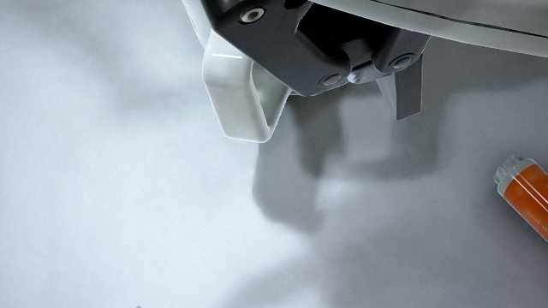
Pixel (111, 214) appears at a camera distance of 49 cm.
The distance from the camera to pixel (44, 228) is 49 cm.
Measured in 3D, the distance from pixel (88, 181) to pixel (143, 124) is 3 cm.
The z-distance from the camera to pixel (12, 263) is 48 cm.
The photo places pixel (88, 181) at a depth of 50 cm.
